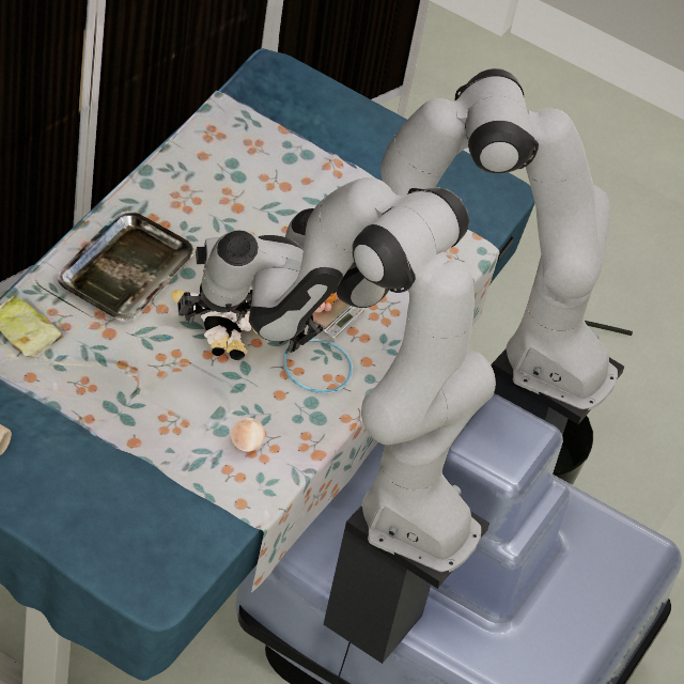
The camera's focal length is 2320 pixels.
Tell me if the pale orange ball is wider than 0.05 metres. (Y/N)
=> Y
